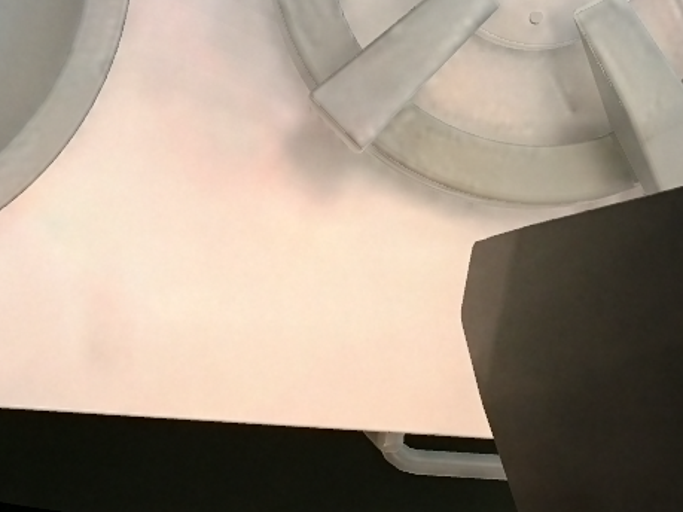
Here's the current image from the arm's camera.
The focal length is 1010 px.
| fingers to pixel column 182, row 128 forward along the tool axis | 12.6 centimeters |
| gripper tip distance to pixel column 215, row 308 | 13.3 centimeters |
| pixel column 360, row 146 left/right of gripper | Right |
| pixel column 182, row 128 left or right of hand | Left |
